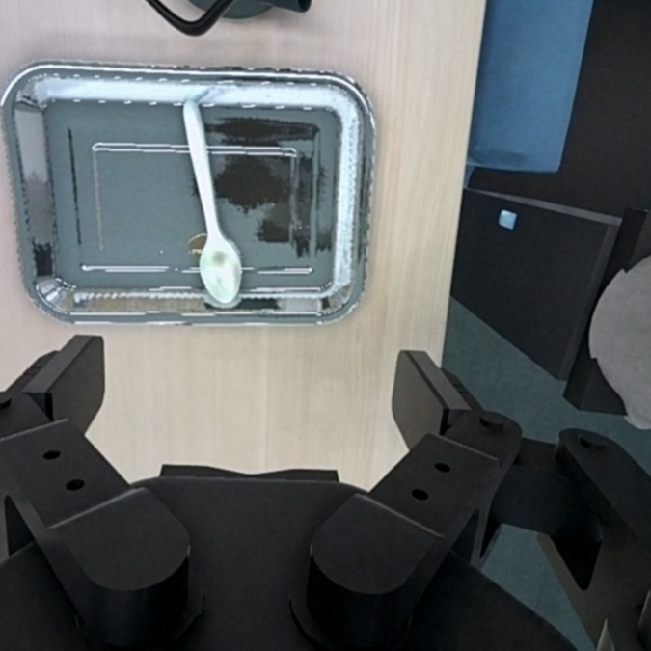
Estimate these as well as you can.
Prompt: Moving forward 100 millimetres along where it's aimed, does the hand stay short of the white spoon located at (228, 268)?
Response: yes

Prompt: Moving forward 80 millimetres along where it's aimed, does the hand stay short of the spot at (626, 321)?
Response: yes

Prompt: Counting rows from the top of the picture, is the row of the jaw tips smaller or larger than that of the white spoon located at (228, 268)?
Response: larger

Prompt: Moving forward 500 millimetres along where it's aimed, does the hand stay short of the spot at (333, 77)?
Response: no

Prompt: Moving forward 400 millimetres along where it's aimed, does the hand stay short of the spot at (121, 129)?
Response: no

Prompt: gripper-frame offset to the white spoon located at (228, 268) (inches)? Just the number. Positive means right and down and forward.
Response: (-0.9, 1.2, 9.5)

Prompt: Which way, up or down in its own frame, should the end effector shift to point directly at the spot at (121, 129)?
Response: up

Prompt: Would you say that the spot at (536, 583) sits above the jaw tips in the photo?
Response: no

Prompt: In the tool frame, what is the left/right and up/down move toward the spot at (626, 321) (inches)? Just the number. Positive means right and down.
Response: (11.0, 2.6)

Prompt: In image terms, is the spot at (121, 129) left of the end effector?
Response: yes

